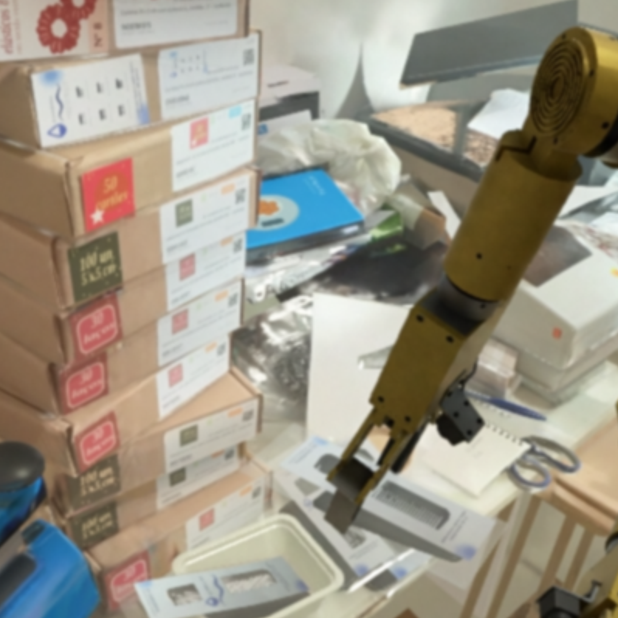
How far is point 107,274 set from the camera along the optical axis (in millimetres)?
657

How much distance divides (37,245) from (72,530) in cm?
32.3

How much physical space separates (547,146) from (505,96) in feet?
4.073

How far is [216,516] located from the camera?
2.916 ft

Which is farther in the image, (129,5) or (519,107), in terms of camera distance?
(519,107)

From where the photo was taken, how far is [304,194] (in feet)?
3.978

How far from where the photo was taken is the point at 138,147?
628 millimetres

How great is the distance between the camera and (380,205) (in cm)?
128.4

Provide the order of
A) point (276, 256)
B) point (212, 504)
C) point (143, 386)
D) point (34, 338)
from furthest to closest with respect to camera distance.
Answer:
point (276, 256) → point (212, 504) → point (143, 386) → point (34, 338)

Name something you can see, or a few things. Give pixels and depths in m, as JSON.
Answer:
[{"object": "comb packet", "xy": [420, 539], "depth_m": 0.603}, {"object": "cardboard box", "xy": [24, 177], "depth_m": 0.600}, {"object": "plastic tray", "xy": [295, 544], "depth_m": 0.876}]

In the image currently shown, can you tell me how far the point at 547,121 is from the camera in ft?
1.348

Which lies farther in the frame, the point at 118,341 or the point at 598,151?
the point at 118,341

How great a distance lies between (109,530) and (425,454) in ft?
1.409

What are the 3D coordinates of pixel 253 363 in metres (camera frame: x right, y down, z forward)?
(-0.080, 0.080, 1.145)

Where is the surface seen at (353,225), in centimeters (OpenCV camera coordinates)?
(6.8, -12.4, 117.3)

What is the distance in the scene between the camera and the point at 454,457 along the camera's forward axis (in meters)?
1.038

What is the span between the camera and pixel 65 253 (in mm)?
615

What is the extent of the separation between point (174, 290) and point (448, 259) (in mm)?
335
